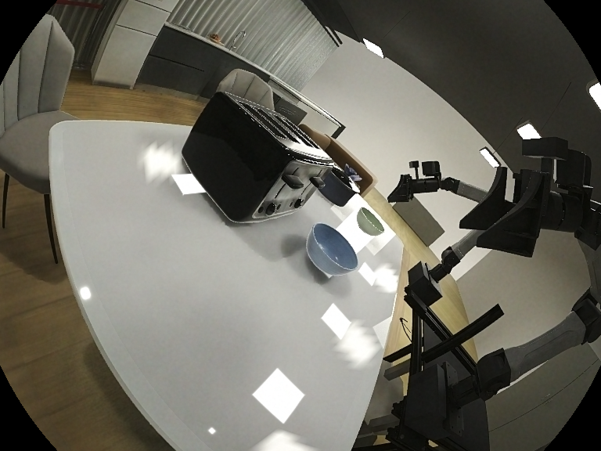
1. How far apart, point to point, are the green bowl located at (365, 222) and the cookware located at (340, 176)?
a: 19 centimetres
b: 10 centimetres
a
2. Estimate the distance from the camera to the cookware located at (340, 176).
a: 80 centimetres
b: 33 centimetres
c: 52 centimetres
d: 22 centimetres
a
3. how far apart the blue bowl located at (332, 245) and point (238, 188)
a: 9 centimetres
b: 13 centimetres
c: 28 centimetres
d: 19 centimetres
c
